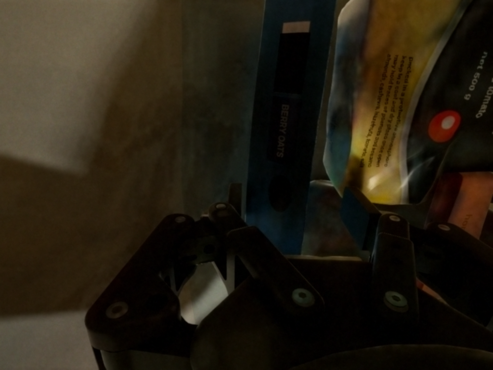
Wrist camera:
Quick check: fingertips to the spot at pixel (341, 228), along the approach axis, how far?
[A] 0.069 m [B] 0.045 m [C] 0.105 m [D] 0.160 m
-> [A] 0.069 m
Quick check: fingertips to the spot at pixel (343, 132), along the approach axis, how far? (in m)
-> 0.019 m.
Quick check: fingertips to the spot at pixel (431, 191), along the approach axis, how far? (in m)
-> 0.007 m.
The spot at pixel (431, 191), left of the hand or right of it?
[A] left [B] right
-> [B] right
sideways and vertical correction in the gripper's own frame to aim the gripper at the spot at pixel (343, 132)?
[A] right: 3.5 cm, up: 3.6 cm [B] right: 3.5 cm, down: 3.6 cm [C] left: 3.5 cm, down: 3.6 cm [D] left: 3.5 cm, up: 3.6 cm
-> [A] right: 3.5 cm, up: 3.6 cm
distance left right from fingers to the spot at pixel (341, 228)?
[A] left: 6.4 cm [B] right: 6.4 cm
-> [B] right: 6.4 cm
